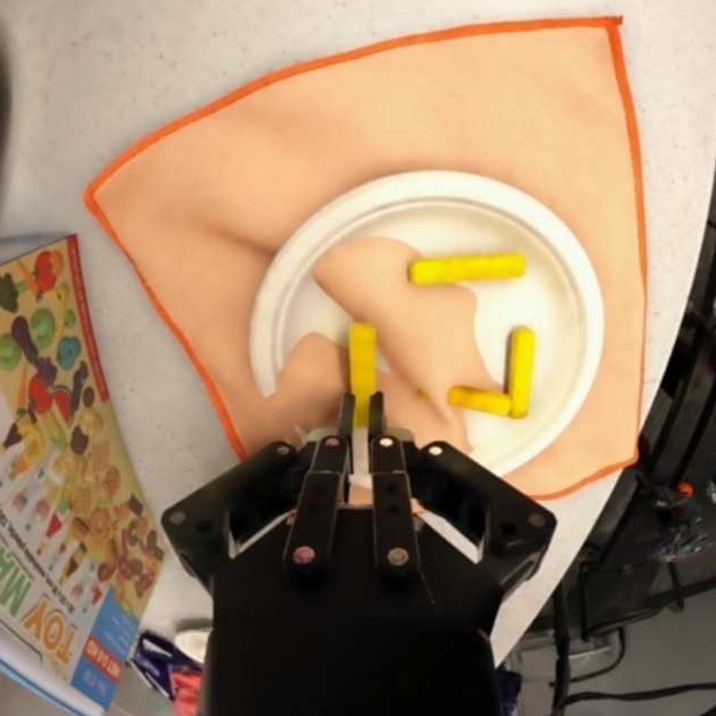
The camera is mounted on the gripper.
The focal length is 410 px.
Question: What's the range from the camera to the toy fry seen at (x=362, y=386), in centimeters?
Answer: 18.7 centimeters.

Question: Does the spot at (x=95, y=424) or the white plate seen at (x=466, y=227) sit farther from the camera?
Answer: The spot at (x=95, y=424).

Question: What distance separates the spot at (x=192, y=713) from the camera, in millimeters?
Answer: 390 millimeters.

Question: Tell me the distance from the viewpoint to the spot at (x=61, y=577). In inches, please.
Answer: 6.8 inches.

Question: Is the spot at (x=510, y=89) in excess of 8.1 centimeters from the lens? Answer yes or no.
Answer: Yes.

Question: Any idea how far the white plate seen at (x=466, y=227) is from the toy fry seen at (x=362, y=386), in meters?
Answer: 0.086 meters.

